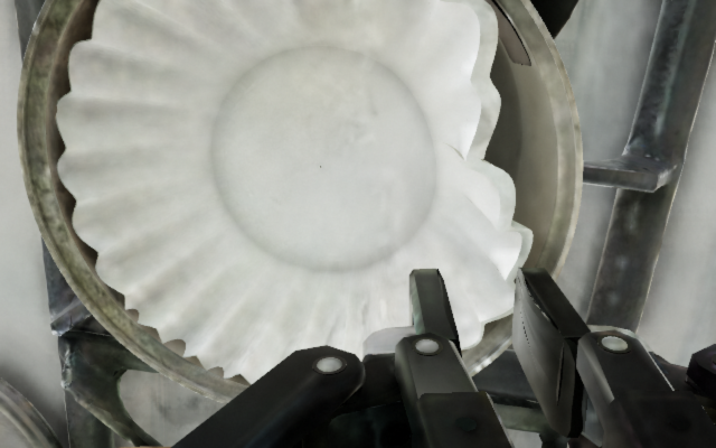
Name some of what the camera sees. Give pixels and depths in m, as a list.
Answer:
- burner grate (672, 74): 0.243 m

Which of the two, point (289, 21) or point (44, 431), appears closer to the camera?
point (289, 21)

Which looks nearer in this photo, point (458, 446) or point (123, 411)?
point (458, 446)

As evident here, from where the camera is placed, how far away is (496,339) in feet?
0.684

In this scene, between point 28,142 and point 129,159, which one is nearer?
point 28,142

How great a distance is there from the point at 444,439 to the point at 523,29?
0.119 m

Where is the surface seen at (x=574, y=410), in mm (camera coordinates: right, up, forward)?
(42, -36, 133)

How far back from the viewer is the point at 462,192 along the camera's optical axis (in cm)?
21.5

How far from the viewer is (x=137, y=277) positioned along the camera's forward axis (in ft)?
0.751

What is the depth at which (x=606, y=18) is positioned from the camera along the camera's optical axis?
27.1 centimetres

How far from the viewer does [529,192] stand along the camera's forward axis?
0.219 meters

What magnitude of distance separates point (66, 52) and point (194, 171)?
0.207ft

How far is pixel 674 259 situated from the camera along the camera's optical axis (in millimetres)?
278

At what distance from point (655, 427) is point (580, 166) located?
10.0cm

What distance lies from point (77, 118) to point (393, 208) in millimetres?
110

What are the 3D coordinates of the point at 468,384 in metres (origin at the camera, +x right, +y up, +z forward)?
(0.018, -0.026, 0.112)

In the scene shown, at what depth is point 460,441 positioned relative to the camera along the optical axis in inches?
3.58

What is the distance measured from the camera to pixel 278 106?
0.241 m
